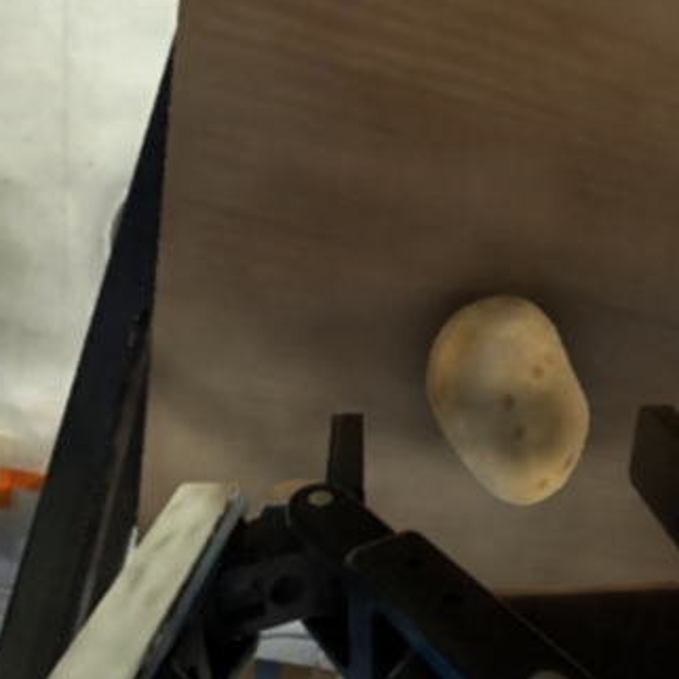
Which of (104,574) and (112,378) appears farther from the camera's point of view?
(112,378)

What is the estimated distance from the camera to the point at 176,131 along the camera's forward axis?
169 mm

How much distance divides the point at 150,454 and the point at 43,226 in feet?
2.691

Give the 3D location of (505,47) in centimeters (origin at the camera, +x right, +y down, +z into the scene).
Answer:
(3.7, -6.2, 15.7)

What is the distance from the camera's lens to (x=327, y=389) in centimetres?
20.4

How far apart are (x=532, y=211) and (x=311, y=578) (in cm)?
10.9

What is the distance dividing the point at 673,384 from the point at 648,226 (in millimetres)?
54

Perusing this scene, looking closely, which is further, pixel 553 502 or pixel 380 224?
pixel 553 502

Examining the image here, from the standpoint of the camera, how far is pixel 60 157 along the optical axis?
90.8 cm

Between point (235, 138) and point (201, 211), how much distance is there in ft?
0.066

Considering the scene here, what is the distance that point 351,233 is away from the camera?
179 millimetres

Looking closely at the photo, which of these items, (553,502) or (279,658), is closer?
(553,502)

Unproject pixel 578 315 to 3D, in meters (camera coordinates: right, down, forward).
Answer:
(0.068, -0.006, 0.189)

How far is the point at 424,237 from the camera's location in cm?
17.9

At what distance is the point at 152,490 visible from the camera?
0.227 meters

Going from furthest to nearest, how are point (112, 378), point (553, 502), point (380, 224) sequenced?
point (112, 378) → point (553, 502) → point (380, 224)

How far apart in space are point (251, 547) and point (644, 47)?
0.136 metres

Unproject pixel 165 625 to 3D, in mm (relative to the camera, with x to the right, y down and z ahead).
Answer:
(-22, 36, 84)

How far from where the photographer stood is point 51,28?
0.839 m

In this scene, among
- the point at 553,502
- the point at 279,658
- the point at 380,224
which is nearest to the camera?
the point at 380,224

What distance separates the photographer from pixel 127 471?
24.2cm

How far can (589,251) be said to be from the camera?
0.588ft

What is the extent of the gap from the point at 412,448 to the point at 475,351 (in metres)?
0.058
